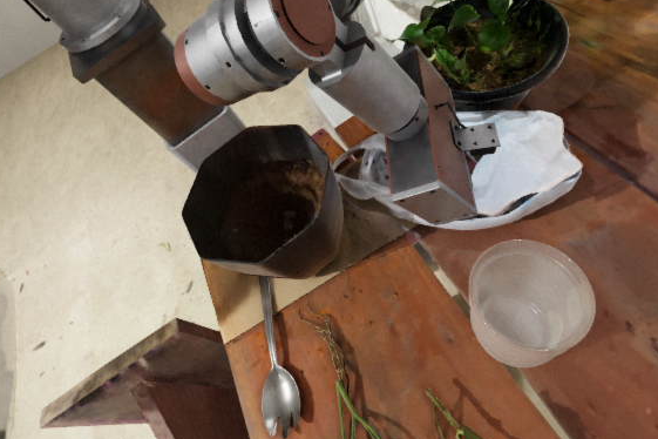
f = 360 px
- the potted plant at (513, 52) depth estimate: 48.7 centimeters
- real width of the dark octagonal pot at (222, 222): 18.8 centimeters
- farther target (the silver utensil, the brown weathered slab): The brown weathered slab
